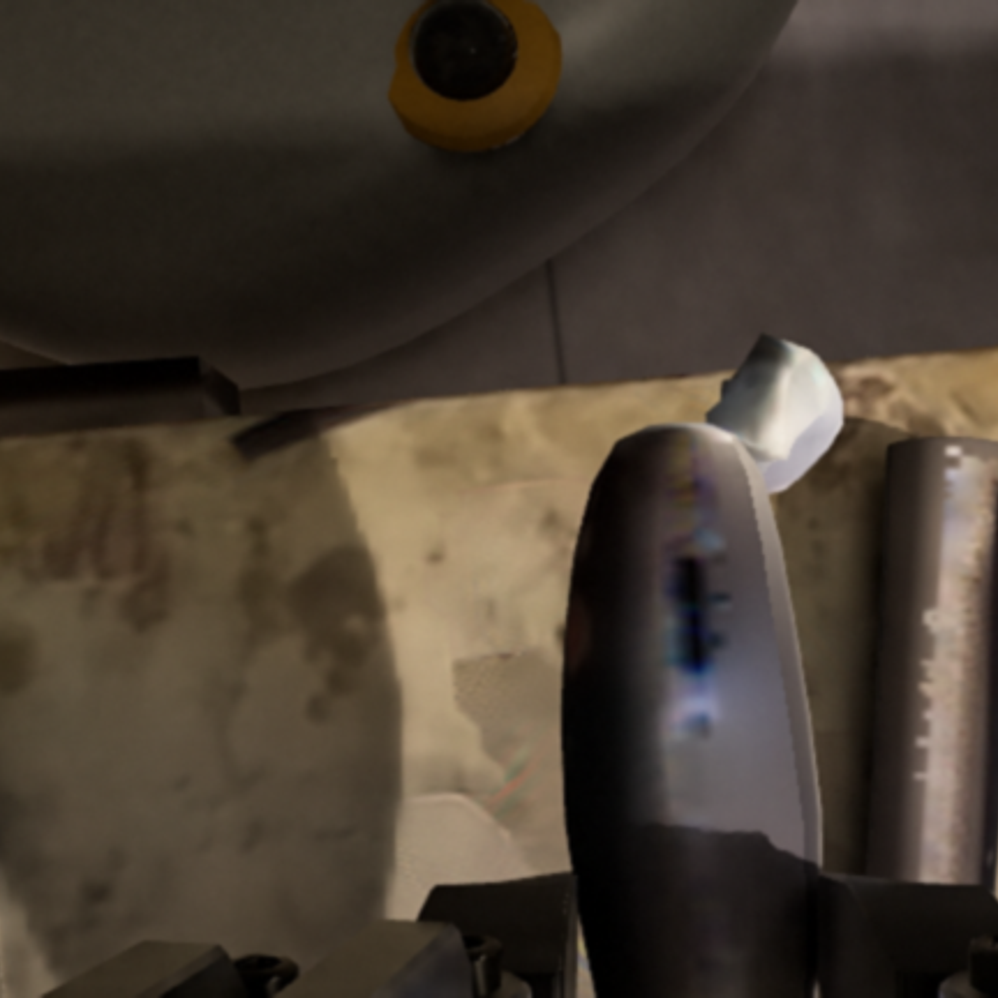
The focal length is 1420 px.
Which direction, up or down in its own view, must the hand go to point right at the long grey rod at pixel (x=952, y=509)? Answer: up
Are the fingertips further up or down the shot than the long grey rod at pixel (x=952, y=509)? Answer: down
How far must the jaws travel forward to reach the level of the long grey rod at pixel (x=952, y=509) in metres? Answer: 0.028 m
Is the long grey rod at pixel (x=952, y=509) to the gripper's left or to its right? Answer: right
